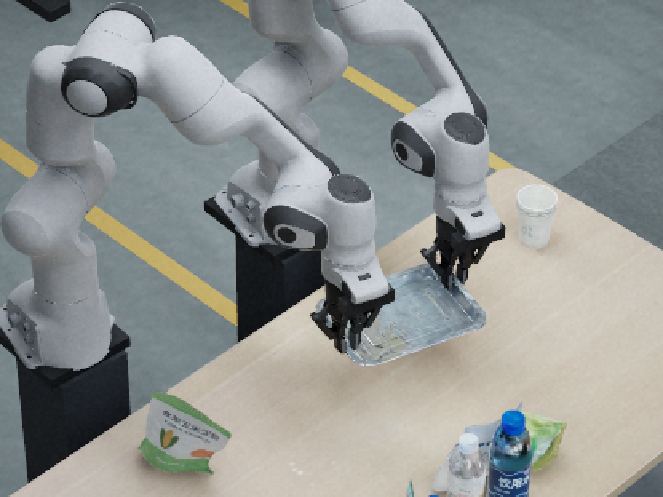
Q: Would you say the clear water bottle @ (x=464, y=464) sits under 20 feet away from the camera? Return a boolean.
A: true
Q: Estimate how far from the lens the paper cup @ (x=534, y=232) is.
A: 15 feet
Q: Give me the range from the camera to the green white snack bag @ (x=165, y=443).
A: 14 feet
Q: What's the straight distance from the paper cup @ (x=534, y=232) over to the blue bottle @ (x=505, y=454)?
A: 2 feet
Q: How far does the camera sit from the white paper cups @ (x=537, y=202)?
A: 16 feet
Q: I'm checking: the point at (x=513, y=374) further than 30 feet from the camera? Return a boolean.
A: false
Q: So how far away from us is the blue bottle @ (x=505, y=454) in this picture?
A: 14 feet
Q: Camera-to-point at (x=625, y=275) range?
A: 15 feet
